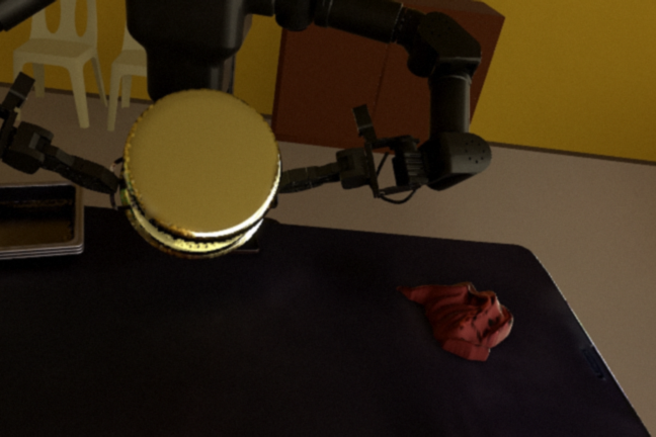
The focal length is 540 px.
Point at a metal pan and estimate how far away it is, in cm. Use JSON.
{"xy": [25, 225], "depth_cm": 115.6}
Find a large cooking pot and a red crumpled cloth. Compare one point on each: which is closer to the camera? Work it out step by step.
Large cooking pot: pixel (191, 201), depth ≈ 81.9 cm
Red crumpled cloth: pixel (464, 334), depth ≈ 100.7 cm
Comparison: 81.9 < 100.7
Answer: large cooking pot
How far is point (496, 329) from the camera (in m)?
1.02
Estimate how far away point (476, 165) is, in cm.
94.6
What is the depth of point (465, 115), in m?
1.02
